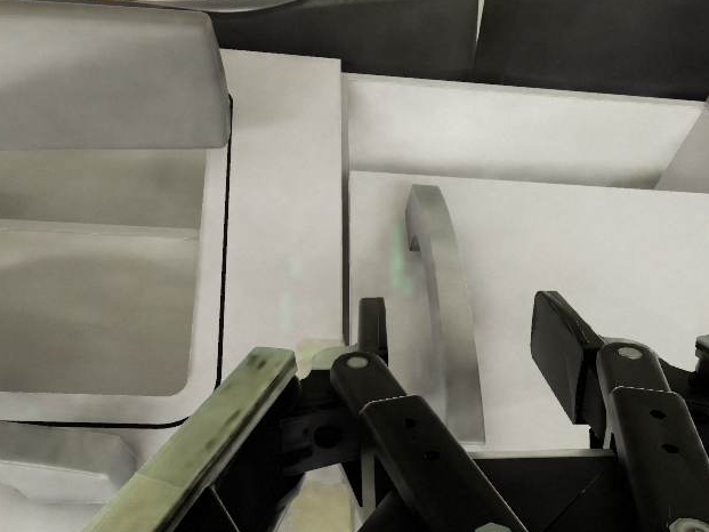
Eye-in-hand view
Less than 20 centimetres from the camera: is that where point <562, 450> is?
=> yes
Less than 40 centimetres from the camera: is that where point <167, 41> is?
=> yes
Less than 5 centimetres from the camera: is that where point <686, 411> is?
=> no
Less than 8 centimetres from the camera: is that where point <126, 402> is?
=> no
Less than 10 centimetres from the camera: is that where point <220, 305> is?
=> no
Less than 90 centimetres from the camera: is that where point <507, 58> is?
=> yes
